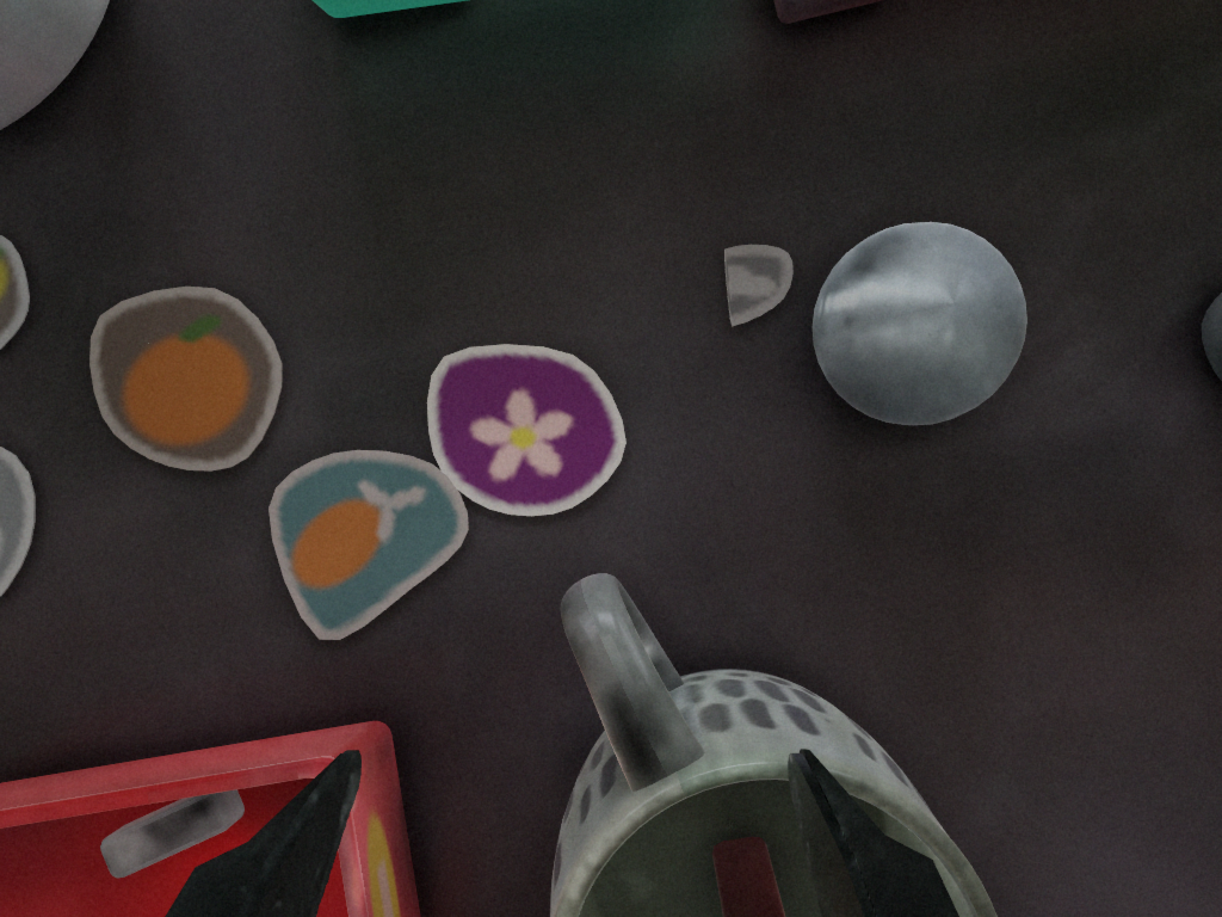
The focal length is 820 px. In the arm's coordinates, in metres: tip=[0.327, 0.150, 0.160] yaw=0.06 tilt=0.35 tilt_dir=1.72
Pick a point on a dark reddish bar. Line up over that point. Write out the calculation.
Dark reddish bar: pixel (757, 897)
Where the gripper would land: (600, 641)
Offset right in the picture: about 0.045 m
Offset up in the picture: about -0.063 m
Picture right, in the arm's axes = (cos(yaw), sin(yaw)) = (cos(0.06), sin(0.06)) = (0.998, 0.060)
Picture up, in the arm's axes = (-sin(yaw), cos(yaw)) = (-0.060, 0.998)
Move = offset right * picture right + offset up * picture up = 0.045 * (0.998, 0.060) + (-0.063) * (-0.060, 0.998) = (0.049, -0.060) m
New position = tip + move = (0.327, 0.150) + (0.049, -0.060) = (0.376, 0.090) m
Length of the move = sqrt(0.049^2 + (-0.060)^2) = 0.077 m
Already lined up (within 0.02 m)? 0.077 >= 0.02, so no
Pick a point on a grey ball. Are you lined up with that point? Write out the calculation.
Grey ball: pixel (878, 320)
Where the gripper would land: (600, 641)
Offset right in the picture: about 0.074 m
Offset up in the picture: about 0.092 m
Picture right, in the arm's axes = (cos(yaw), sin(yaw)) = (cos(0.06), sin(0.06)) = (0.998, 0.060)
Picture up, in the arm's axes = (-sin(yaw), cos(yaw)) = (-0.060, 0.998)
Move = offset right * picture right + offset up * picture up = 0.074 * (0.998, 0.060) + 0.092 * (-0.060, 0.998) = (0.068, 0.096) m
New position = tip + move = (0.327, 0.150) + (0.068, 0.096) = (0.395, 0.246) m
Length of the move = sqrt(0.068^2 + 0.096^2) = 0.118 m
Lined up (within 0.02 m)? 0.118 >= 0.02, so no
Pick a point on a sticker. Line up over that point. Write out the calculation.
Sticker: pixel (344, 580)
Where the gripper would land: (600, 641)
Offset right in the picture: about -0.081 m
Offset up in the picture: about 0.019 m
Picture right, in the arm's axes = (cos(yaw), sin(yaw)) = (cos(0.06), sin(0.06)) = (0.998, 0.060)
Picture up, in the arm's axes = (-sin(yaw), cos(yaw)) = (-0.060, 0.998)
Move = offset right * picture right + offset up * picture up = -0.081 * (0.998, 0.060) + 0.019 * (-0.060, 0.998) = (-0.082, 0.014) m
New position = tip + move = (0.327, 0.150) + (-0.082, 0.014) = (0.245, 0.164) m
Length of the move = sqrt((-0.082)^2 + 0.014^2) = 0.083 m
Already lined up (within 0.02 m)? 0.083 >= 0.02, so no
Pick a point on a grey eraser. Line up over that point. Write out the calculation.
Grey eraser: pixel (201, 823)
Where the gripper would land: (600, 641)
Offset right in the picture: about -0.118 m
Offset up in the picture: about -0.052 m
Picture right, in the arm's axes = (cos(yaw), sin(yaw)) = (cos(0.06), sin(0.06)) = (0.998, 0.060)
Picture up, in the arm's axes = (-sin(yaw), cos(yaw)) = (-0.060, 0.998)
Move = offset right * picture right + offset up * picture up = -0.118 * (0.998, 0.060) + (-0.052) * (-0.060, 0.998) = (-0.115, -0.059) m
New position = tip + move = (0.327, 0.150) + (-0.115, -0.059) = (0.212, 0.091) m
Length of the move = sqrt((-0.115)^2 + (-0.059)^2) = 0.129 m
Already lined up (within 0.02 m)? 0.129 >= 0.02, so no
